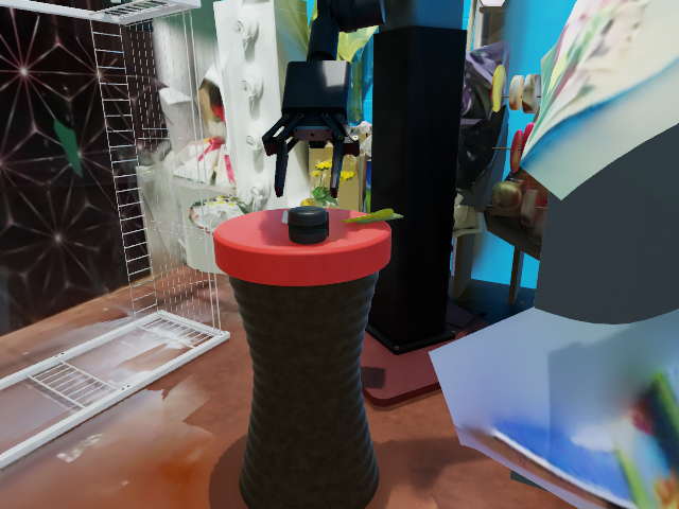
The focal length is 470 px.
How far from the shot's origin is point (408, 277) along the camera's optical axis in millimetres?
1130

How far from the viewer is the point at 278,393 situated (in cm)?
70.1

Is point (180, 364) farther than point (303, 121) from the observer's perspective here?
Yes

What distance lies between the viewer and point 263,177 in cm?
173.3

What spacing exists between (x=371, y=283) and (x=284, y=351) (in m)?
0.155

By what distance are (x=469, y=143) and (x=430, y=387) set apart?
741 mm

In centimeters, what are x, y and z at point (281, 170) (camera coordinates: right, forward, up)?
(-7.6, 62.0, 11.1)

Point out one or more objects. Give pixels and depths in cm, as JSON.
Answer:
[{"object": "yellow flower arrangement", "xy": [321, 193], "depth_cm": 171.3}, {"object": "caster", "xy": [300, 229], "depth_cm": 60.9}, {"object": "red stool", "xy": [290, 427], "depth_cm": 70.6}]

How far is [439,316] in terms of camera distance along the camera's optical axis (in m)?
1.215

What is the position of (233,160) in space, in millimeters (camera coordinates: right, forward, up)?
(-396, 1772, 352)

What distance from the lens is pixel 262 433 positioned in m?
0.734

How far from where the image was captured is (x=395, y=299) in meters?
1.155

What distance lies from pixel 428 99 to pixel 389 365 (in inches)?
23.99

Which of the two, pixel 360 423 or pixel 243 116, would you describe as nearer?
pixel 360 423

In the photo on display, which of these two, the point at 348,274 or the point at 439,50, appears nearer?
the point at 348,274

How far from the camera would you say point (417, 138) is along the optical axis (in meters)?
1.033

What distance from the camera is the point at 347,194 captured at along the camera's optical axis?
1.742 metres

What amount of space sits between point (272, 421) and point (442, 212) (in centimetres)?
64.2
